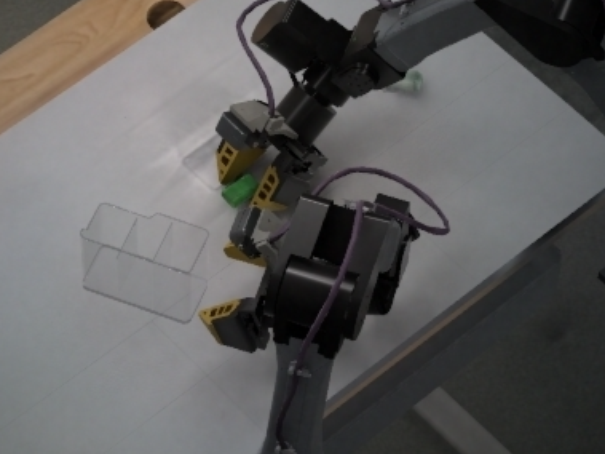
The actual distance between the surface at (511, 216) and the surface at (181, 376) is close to 0.42 metres.
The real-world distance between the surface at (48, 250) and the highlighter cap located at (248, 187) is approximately 0.23 metres.
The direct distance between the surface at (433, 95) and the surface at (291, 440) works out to 0.65 metres.
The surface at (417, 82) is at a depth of 3.67 metres.
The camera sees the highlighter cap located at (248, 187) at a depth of 3.58 metres.
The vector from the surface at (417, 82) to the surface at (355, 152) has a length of 0.11 metres.
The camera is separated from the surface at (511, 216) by 3.59 metres.
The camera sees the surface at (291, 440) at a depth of 3.16 metres.
